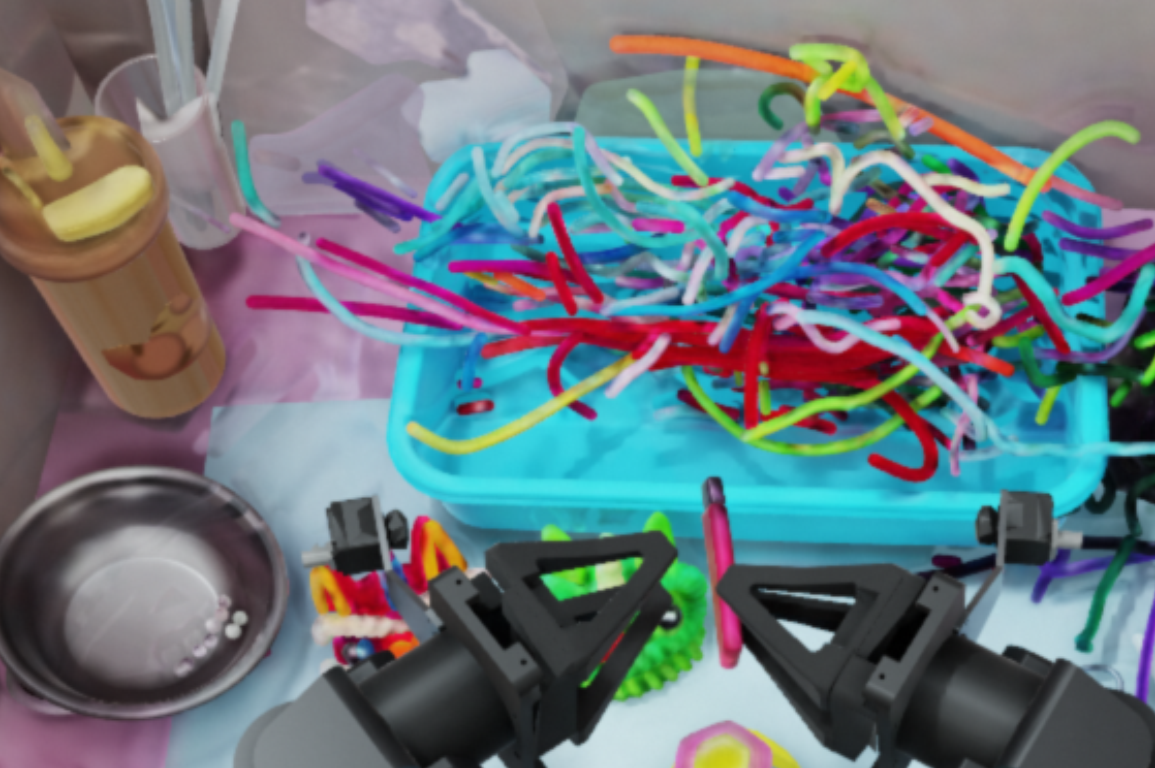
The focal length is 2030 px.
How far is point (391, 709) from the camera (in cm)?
82.6
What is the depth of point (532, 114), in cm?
111.5
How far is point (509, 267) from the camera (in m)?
1.088
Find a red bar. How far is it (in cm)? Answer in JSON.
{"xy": [718, 531], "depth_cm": 89.3}
